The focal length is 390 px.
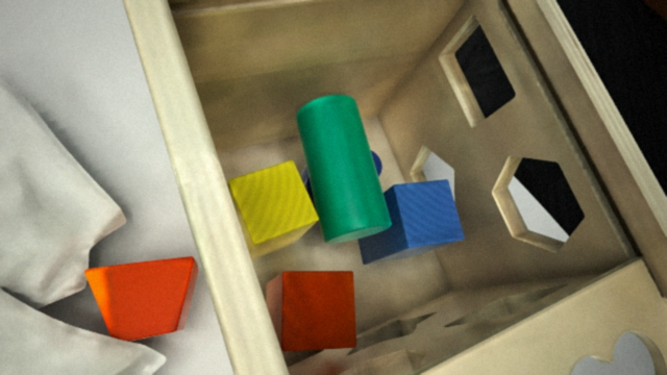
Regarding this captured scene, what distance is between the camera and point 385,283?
225 mm

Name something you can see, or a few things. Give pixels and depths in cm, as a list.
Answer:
- green cylinder (350, 209): 15.9 cm
- red block (116, 293): 16.4 cm

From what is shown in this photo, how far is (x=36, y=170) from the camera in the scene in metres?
0.17

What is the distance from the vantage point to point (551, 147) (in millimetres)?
147

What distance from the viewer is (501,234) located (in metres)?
0.18

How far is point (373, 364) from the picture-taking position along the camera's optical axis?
0.485 feet

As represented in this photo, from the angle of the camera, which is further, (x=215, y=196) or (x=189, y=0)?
(x=189, y=0)

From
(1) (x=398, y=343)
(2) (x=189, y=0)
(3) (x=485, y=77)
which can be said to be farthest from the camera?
(3) (x=485, y=77)

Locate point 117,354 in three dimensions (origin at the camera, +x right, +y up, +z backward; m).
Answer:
(-0.085, -0.066, -0.154)

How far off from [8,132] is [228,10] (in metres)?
0.12

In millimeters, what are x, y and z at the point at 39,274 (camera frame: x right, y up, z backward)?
(-123, -36, -164)

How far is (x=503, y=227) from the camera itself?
0.18 meters

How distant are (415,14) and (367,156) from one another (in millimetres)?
62

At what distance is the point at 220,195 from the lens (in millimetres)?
86

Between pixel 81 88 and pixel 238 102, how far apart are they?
0.12 metres

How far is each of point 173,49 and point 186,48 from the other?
38 mm

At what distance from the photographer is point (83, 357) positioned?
14.7 centimetres

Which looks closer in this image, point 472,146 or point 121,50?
point 472,146
